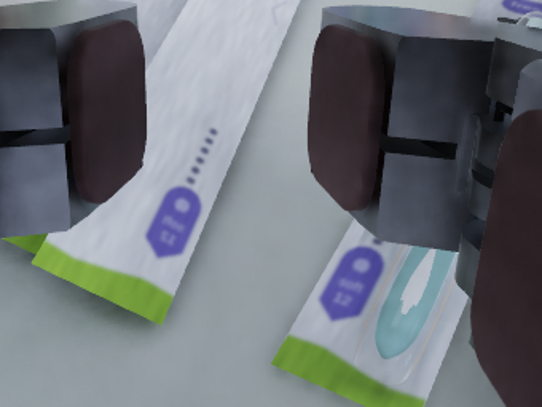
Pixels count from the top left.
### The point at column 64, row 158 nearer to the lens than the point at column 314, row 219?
Yep

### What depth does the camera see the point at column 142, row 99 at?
0.137 m

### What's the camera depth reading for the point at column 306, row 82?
0.308 m

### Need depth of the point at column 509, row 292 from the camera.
0.072 m

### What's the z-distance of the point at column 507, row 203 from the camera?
0.073 m

